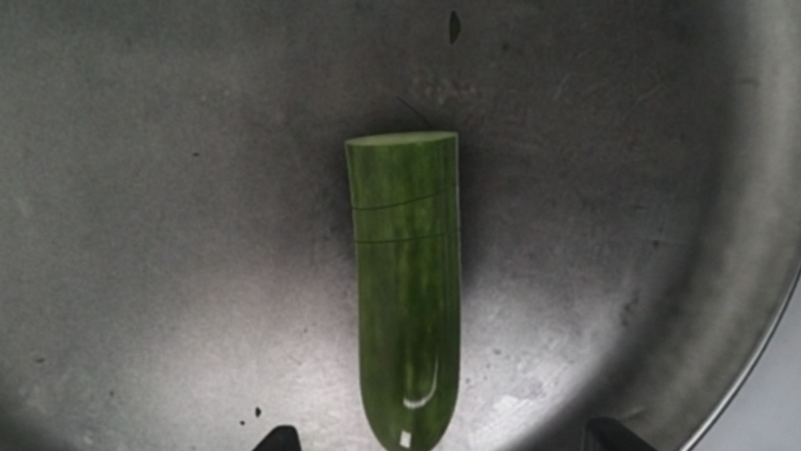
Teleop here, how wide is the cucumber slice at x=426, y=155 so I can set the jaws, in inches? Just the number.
1.0
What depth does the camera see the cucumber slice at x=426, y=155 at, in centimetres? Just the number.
12.9
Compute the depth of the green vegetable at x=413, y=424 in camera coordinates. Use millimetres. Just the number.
138
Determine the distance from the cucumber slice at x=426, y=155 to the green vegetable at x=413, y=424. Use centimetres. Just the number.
6.3
